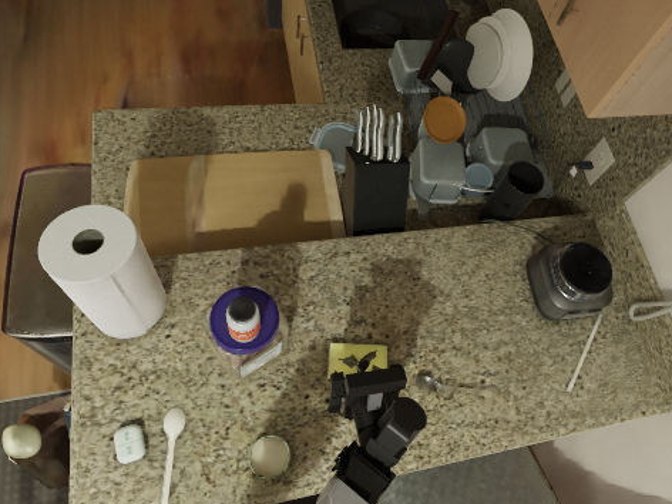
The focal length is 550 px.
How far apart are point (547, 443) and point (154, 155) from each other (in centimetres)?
145.2

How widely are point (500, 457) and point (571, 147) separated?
0.834 meters

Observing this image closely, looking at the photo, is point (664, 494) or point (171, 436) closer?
point (171, 436)

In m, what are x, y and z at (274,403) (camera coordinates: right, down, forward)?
(-0.113, 0.289, 1.088)

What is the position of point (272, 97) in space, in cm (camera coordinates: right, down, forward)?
(-28.1, -71.1, 258.1)

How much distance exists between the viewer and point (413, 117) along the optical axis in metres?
1.524

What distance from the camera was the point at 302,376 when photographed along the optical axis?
43.84 inches

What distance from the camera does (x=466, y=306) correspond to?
120.9 centimetres

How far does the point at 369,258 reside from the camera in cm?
123.3

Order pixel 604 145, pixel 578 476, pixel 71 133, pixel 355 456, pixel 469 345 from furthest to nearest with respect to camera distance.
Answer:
pixel 71 133 > pixel 578 476 > pixel 604 145 > pixel 469 345 > pixel 355 456

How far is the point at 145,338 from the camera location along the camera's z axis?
1.116m

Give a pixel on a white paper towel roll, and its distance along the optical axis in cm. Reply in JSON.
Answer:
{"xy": [124, 271], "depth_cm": 89.5}

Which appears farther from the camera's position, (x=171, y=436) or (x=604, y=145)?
(x=604, y=145)

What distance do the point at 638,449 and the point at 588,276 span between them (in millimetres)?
499

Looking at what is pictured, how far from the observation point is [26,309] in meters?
1.431

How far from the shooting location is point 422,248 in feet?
4.122

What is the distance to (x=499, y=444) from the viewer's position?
1094 millimetres

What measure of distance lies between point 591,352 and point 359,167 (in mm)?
666
